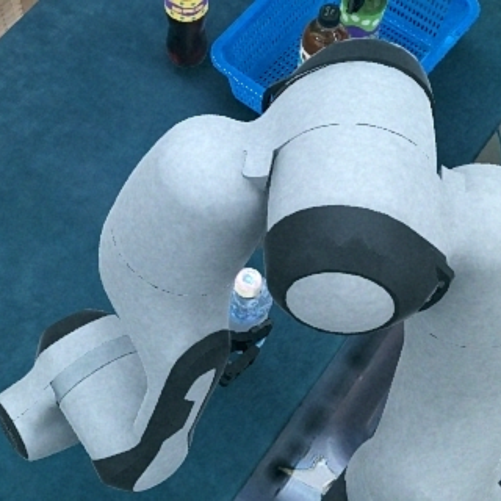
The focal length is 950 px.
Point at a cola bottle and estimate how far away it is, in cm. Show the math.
Location: (188, 50)
Opposite edges: (167, 33), (206, 33)
Span in the image = 206 - 167 = 39 px
True span ≈ 5.8 cm
Distance from the camera = focal length * true span / span in the image = 950 * 5.8 / 39 = 141.3 cm
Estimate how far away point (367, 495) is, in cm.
108.5
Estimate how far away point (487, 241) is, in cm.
61.7
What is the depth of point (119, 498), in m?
1.174
